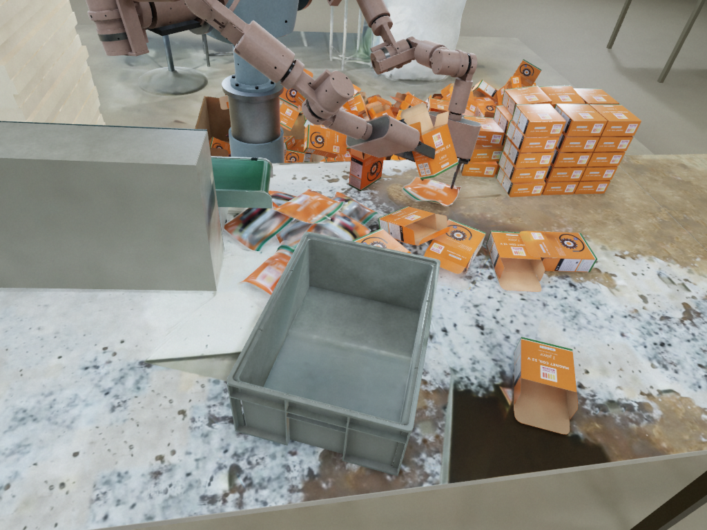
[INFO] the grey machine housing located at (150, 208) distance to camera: 0.914 m.
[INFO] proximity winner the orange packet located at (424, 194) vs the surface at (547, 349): The surface at (547, 349).
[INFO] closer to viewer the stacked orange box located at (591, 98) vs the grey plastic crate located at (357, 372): The grey plastic crate.
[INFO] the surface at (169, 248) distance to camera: 0.981 m.
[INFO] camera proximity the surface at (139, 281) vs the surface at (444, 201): The surface at (139, 281).
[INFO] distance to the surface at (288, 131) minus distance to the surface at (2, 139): 1.987 m.
